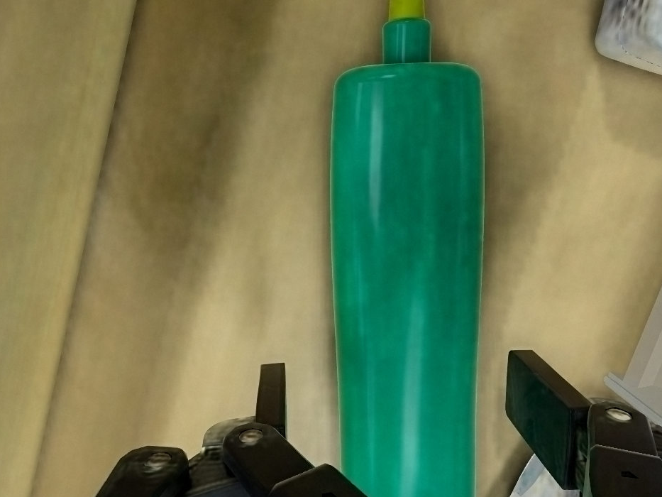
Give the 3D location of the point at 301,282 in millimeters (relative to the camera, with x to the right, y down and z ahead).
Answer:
(-10, 12, 187)

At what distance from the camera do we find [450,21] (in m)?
0.17

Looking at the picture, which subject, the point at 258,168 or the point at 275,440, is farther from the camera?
the point at 258,168

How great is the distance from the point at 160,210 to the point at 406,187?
0.08m

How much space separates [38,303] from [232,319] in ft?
0.20

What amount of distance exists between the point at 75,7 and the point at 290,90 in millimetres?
67

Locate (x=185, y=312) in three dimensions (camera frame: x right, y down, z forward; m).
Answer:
(-0.049, 0.022, 0.186)

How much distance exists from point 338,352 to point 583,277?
3.61 inches

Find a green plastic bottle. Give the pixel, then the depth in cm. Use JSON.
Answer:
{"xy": [427, 419], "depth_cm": 16.7}

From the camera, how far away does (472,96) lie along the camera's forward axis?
0.15 meters

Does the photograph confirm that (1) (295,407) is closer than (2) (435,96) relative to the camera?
No

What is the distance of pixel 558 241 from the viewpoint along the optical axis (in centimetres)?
19.0

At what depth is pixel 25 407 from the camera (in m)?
0.17

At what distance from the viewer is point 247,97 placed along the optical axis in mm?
173

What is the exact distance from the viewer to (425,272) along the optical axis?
15.7 cm

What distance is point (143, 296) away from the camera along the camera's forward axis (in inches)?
7.24

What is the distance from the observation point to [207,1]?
0.17 meters

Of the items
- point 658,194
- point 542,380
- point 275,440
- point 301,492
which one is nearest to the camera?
point 301,492
